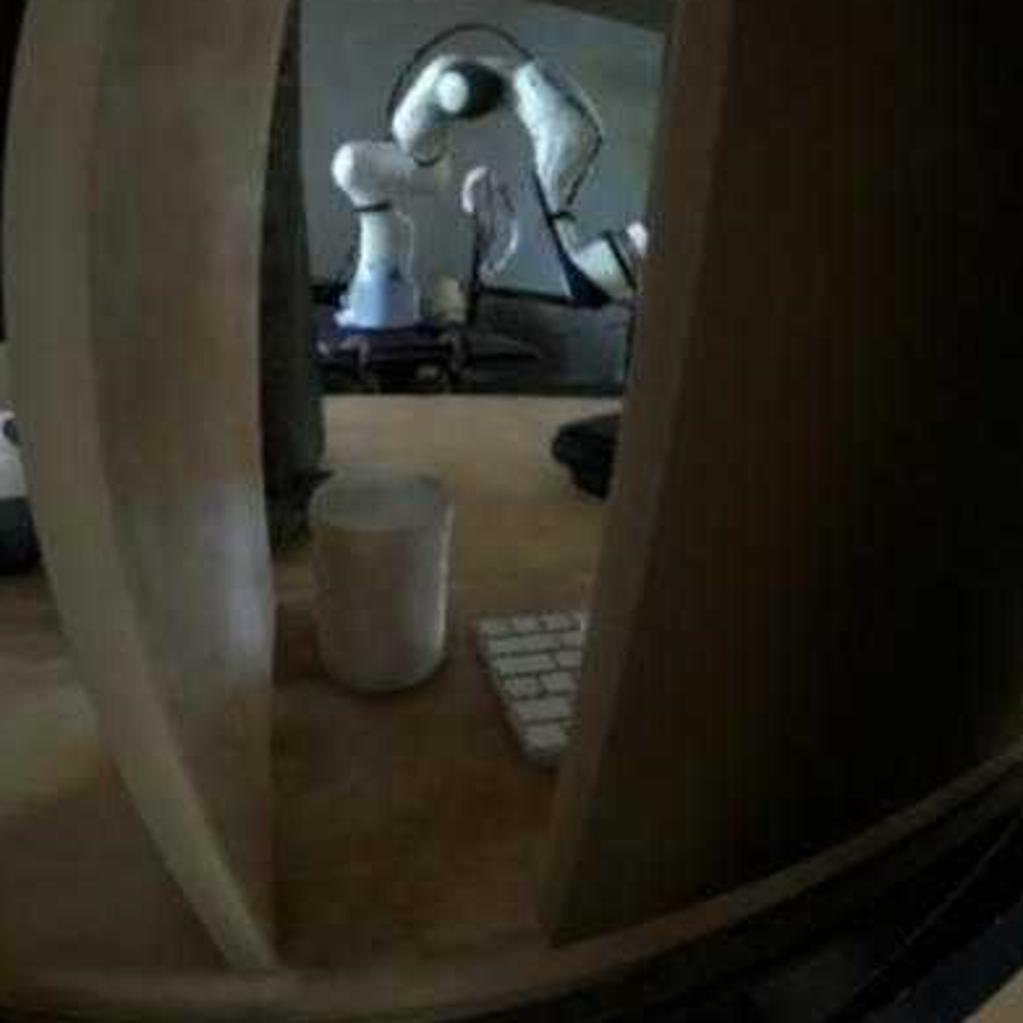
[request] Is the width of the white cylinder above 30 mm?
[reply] yes
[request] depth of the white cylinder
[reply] 267 mm
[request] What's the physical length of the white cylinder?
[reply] 112 mm
